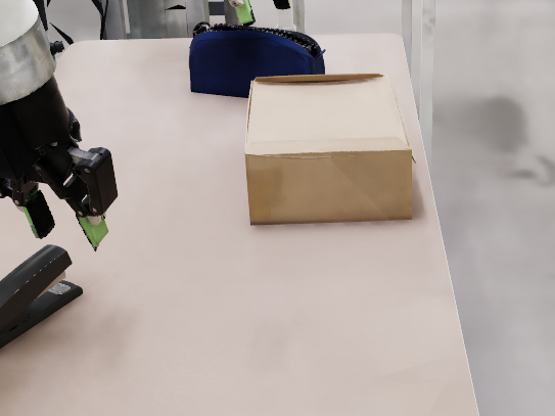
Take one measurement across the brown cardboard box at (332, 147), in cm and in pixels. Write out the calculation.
Physical span ≈ 18.3 cm
Edge pixels: (244, 151), (411, 145)
Span in pixels = √((411 − 244)² + (151 − 145)²) = 167 px
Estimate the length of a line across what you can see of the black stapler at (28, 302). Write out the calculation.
Physical span ≈ 5.6 cm
Edge pixels: (9, 273), (41, 321)
Span in pixels = √((41 − 9)² + (321 − 273)²) = 58 px
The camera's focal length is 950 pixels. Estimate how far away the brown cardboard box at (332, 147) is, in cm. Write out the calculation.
Depth = focal length × physical span / span in pixels = 950 × 18.3 / 167 = 104.1 cm
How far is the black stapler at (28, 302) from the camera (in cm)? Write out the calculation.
Depth = focal length × physical span / span in pixels = 950 × 5.6 / 58 = 91.7 cm
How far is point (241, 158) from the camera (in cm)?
123.8
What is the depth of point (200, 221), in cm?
108.4
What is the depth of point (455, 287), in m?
2.573
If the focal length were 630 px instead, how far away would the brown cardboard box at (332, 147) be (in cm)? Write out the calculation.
Depth = focal length × physical span / span in pixels = 630 × 18.3 / 167 = 69.0 cm
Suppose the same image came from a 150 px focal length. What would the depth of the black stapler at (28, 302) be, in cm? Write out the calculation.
Depth = focal length × physical span / span in pixels = 150 × 5.6 / 58 = 14.5 cm
